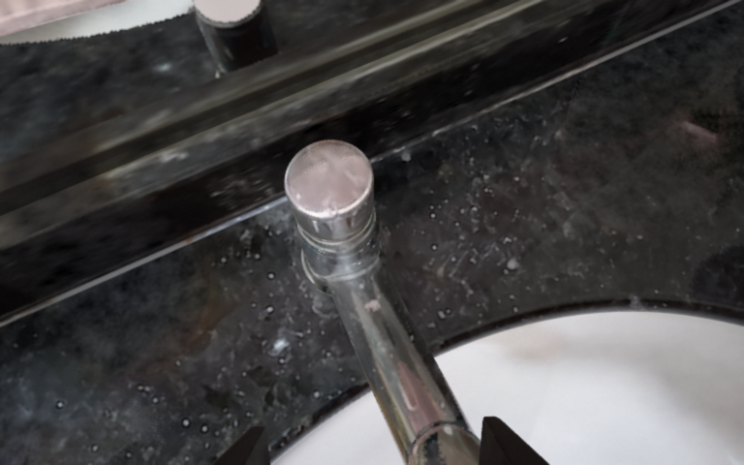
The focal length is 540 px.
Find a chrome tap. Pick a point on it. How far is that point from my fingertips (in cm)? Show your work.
Where the fingertips would meet: at (373, 446), depth: about 11.1 cm
Chrome tap: at (321, 177), depth: about 18.4 cm
Ahead = object depth - fingertip depth = 18.4 - 11.1 = 7.3 cm
Right of the fingertips: about -1.8 cm
Down from the fingertips: about -6.3 cm
Straight-line distance = sqrt(ahead^2 + right^2 + down^2) = sqrt(7.3^2 + (-1.8)^2 + (-6.3)^2) = 9.8 cm
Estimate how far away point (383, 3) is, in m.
0.21
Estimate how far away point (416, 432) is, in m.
0.17
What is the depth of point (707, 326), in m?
0.27
